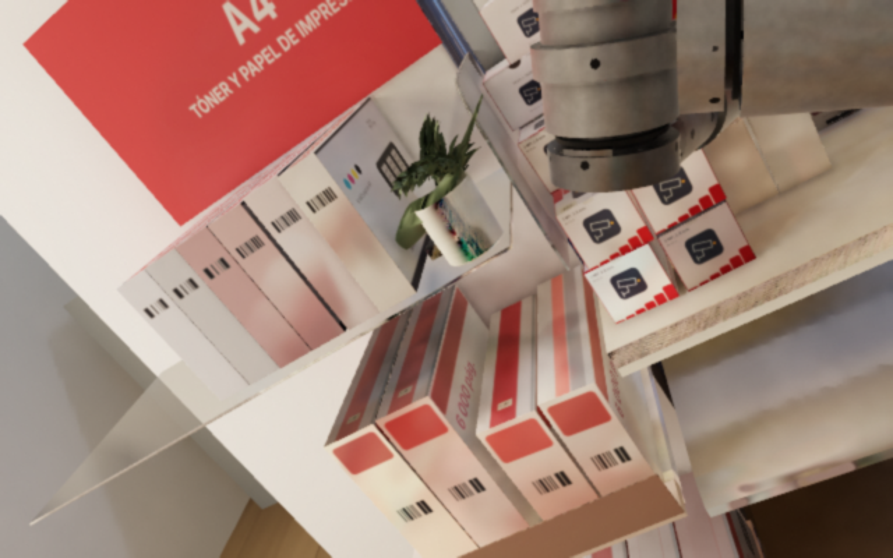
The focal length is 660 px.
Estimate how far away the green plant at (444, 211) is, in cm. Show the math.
Actual size: about 19.0 cm
Edge pixels: (431, 121), (453, 266)
Size in the image = sqrt((453 - 431)^2 + (266 - 121)^2) = 147 px
Depth = focal length * actual size / size in the image = 660 * 19.0 / 147 = 85.3 cm
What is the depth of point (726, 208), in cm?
85.4
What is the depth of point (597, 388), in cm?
92.4
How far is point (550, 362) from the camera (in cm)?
101.9
